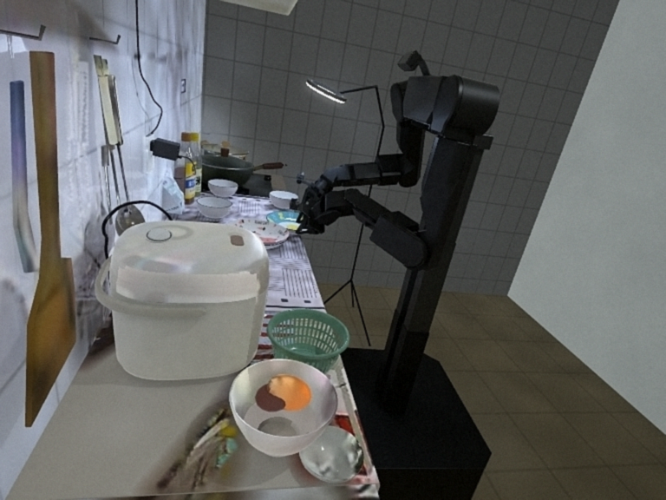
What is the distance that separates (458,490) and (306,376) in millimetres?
1029

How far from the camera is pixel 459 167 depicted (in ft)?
3.079

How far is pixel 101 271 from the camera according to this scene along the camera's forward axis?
64.2 cm

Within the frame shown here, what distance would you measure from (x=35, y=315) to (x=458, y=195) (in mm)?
865

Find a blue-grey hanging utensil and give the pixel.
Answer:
[17,191]

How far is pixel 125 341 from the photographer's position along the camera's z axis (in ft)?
2.006

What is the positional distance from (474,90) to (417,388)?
3.821ft

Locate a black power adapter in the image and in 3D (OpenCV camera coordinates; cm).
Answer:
(173, 148), at (-41.3, -26.5, 103.9)

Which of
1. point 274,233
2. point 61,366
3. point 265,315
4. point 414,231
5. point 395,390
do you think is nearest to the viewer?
point 61,366

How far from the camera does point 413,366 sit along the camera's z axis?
1390 millimetres

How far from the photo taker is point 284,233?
4.203 feet

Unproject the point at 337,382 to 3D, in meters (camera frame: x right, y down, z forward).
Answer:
(0.009, 0.241, 0.730)

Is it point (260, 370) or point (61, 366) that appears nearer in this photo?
point (61, 366)

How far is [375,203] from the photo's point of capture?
1.122 metres

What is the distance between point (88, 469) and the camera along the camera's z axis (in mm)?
502

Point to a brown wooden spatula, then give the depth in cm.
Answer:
[60,301], 45.4 cm

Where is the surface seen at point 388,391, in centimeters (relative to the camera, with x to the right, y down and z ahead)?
(19.8, 50.7, 144.0)

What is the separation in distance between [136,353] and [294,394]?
0.256m

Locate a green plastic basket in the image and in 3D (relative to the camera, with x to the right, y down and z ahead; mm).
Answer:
[293,353], at (-65, 171, 661)

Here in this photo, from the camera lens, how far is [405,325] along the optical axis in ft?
4.436

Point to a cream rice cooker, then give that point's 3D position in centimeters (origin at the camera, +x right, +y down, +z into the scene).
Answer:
[206,328], at (-19.5, 12.1, 61.7)

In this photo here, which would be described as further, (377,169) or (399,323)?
(377,169)
